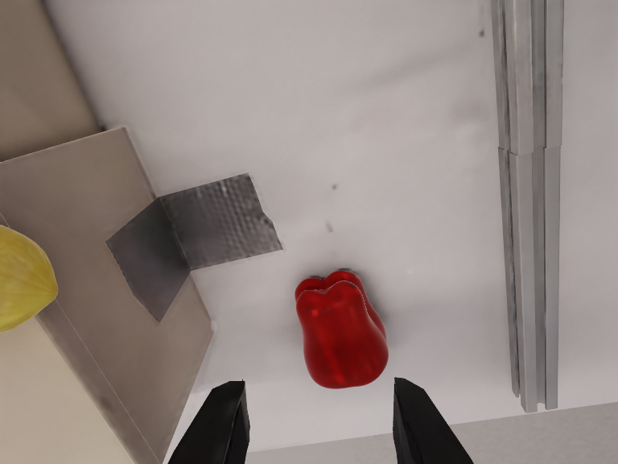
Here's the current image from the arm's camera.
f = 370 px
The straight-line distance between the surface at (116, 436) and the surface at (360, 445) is 145 centimetres.
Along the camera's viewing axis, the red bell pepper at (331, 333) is 20 centimetres out.
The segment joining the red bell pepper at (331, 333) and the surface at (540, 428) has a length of 153 centimetres.
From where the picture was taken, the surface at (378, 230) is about 21 centimetres away.
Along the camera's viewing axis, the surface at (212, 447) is 11 centimetres out.
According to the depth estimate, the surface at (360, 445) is 137 centimetres from the camera.
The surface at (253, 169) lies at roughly 20 centimetres from the camera.
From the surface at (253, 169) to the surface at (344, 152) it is 5 centimetres.
